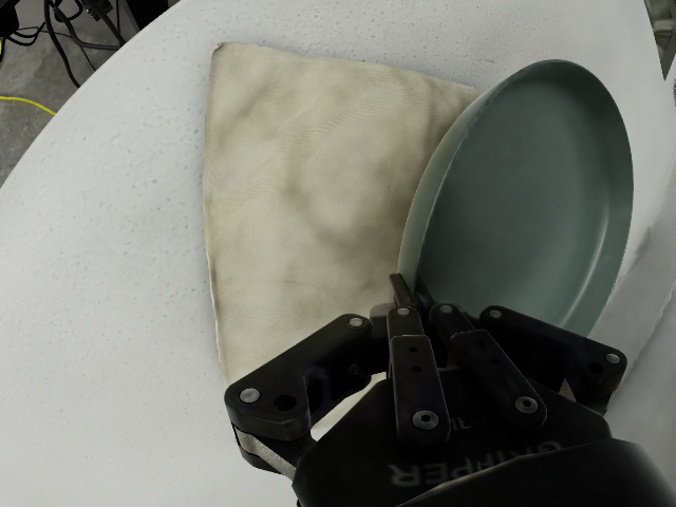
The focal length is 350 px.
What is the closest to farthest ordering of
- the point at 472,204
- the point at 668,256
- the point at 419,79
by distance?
the point at 472,204
the point at 419,79
the point at 668,256

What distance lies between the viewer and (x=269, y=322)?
221 millimetres

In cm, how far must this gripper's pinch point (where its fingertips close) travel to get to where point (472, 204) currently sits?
6.4

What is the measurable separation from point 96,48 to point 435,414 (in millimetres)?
394

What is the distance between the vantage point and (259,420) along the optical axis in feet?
0.256

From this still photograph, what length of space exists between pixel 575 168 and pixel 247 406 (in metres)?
0.267

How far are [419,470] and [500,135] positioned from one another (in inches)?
7.02

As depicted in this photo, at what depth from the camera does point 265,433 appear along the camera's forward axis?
0.260ft

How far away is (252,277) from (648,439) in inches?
21.65

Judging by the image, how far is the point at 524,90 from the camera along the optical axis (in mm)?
173

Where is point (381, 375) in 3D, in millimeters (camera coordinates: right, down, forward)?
(37, 104, 279)

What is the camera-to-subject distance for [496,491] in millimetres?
33

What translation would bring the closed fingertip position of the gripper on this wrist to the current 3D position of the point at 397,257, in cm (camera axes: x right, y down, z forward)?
(1.0, -1.6, 7.8)

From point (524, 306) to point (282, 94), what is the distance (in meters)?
0.225

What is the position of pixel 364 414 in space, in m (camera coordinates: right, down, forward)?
(0.007, 0.040, 0.080)

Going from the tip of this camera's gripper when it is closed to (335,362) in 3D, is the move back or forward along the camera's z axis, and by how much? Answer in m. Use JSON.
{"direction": "back", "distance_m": 0.044}

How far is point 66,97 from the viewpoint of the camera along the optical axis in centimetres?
71.6

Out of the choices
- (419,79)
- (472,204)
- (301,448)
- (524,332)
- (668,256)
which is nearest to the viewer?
(301,448)

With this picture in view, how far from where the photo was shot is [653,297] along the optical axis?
0.400m

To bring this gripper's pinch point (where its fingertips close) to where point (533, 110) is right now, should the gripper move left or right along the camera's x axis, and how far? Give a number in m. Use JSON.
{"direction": "right", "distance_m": 0.091}

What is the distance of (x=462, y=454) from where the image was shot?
64 millimetres

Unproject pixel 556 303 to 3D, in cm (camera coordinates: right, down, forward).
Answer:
(19.0, 4.4, 25.7)

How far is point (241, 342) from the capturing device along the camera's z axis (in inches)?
8.66

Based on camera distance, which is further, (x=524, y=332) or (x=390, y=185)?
(x=390, y=185)

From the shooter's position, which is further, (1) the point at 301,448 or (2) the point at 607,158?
(2) the point at 607,158

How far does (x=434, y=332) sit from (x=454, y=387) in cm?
3.8

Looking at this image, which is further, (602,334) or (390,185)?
(602,334)
